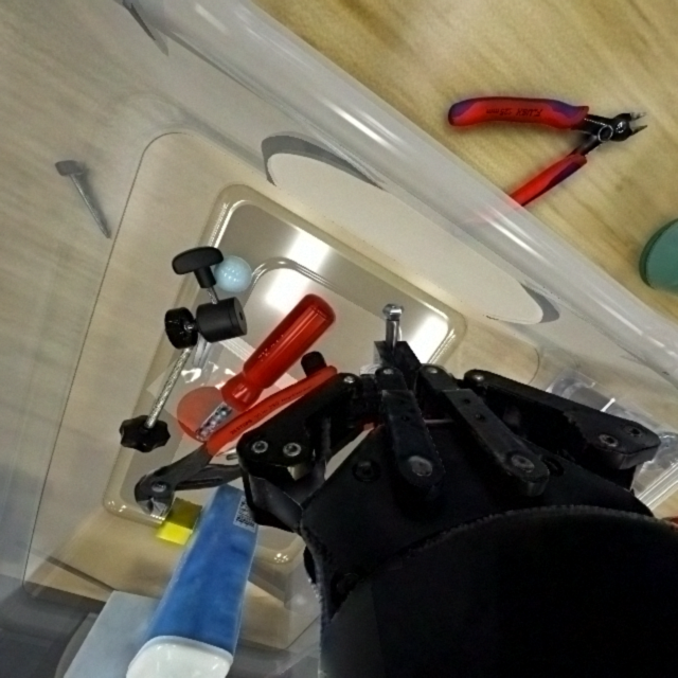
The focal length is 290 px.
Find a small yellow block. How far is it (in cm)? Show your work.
Location: (183, 518)
Endpoints: (166, 514), (192, 527)
Span in pixels = sqrt((192 - 166)^2 + (527 - 514)^2) = 29 px
Real span: about 2.7 cm
Depth = focal length * real span / span in pixels = 290 * 2.7 / 29 = 27.0 cm
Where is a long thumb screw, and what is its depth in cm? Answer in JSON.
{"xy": [135, 429], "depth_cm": 23.0}
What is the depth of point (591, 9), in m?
0.165
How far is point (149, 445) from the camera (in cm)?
22.4
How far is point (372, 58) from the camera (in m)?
0.169
